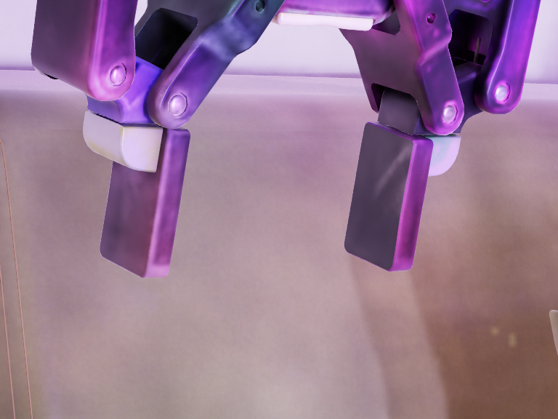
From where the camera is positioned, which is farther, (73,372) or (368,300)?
(368,300)

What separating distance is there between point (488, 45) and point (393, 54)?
38 millimetres

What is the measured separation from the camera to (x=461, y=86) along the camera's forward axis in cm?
52.0

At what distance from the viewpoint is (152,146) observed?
46.3 centimetres

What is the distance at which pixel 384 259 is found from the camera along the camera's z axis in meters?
0.52

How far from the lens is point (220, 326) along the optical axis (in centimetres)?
78.7

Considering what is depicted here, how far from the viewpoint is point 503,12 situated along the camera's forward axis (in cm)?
51.7

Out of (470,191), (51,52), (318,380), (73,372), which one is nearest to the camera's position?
(51,52)

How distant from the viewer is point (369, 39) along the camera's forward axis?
51.1 cm

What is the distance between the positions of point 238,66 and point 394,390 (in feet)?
0.75

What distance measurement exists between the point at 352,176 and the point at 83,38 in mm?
411

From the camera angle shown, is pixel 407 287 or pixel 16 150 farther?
pixel 407 287

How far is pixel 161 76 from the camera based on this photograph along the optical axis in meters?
0.46

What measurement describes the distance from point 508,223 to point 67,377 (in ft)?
0.79

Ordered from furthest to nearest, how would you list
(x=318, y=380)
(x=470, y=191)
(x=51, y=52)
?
(x=470, y=191) > (x=318, y=380) > (x=51, y=52)

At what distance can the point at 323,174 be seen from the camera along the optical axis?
83.7cm

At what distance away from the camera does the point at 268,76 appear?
962 millimetres

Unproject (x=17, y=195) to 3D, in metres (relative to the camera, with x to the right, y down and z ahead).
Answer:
(-0.102, -0.005, 0.753)

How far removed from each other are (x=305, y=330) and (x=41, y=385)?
0.401ft

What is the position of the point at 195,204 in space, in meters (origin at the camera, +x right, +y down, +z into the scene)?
(-0.034, -0.002, 0.795)

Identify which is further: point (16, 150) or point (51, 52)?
point (16, 150)

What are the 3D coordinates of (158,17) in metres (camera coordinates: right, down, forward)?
(-0.030, -0.047, 0.476)

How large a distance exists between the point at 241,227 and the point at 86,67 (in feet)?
1.20
